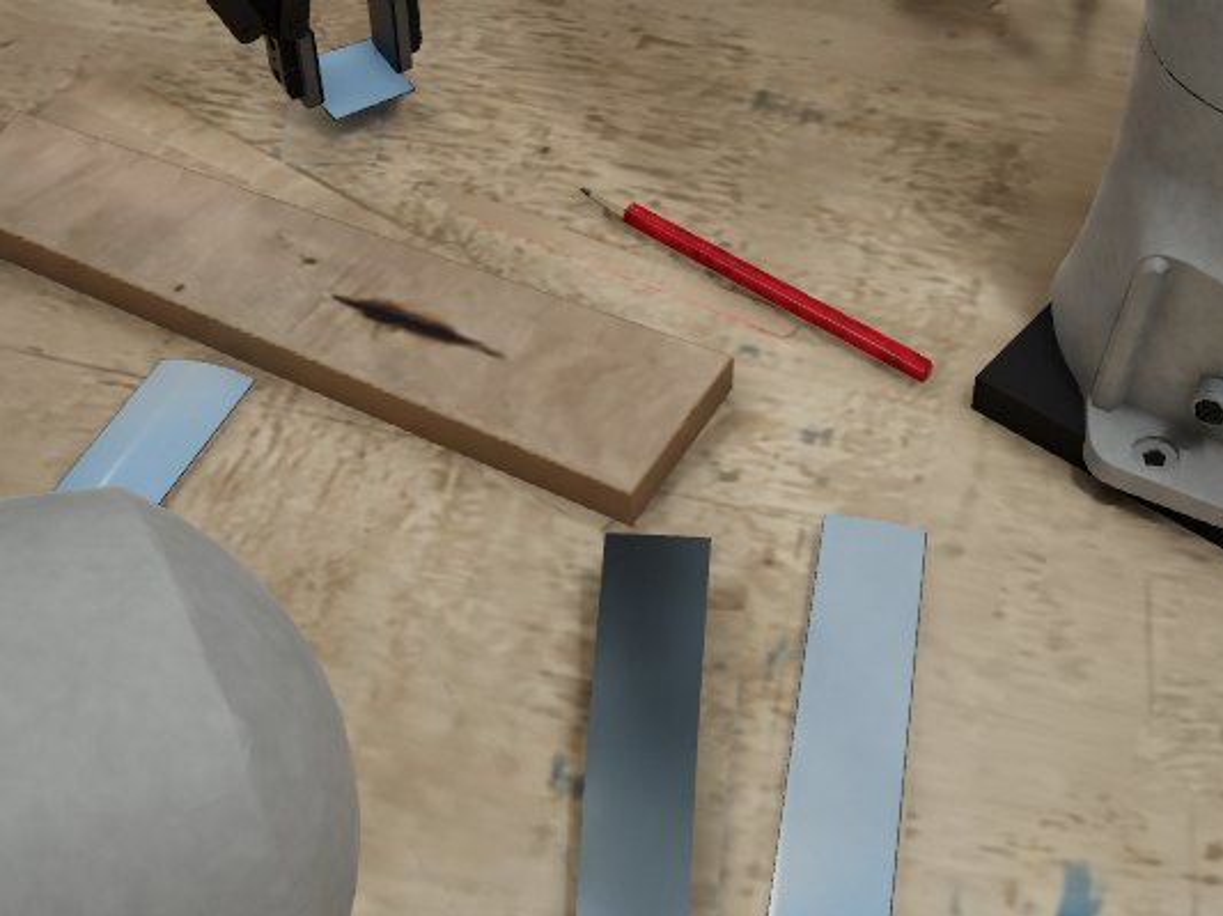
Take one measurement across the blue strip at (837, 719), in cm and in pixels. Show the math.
True span ~ 3.6 cm
Edges: (796, 715), (908, 726)
Span in pixels = sqrt((908 - 796)**2 + (726 - 715)**2) = 113 px
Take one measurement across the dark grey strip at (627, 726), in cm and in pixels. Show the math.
True span ~ 3.4 cm
Edges: (589, 724), (697, 730)
Span in pixels = sqrt((697 - 589)**2 + (730 - 724)**2) = 108 px
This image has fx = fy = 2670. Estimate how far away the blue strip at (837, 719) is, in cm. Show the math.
Distance from the camera = focal length * true span / span in pixels = 2670 * 3.6 / 113 = 85.1 cm
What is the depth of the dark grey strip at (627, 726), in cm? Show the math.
Distance from the camera = focal length * true span / span in pixels = 2670 * 3.4 / 108 = 84.1 cm
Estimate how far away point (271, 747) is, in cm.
39.8
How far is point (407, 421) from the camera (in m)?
0.95
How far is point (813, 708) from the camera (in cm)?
87.2
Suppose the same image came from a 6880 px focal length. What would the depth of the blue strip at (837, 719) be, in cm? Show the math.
Distance from the camera = focal length * true span / span in pixels = 6880 * 3.6 / 113 = 219.2 cm
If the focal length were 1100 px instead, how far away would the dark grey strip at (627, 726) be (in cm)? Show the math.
Distance from the camera = focal length * true span / span in pixels = 1100 * 3.4 / 108 = 34.6 cm
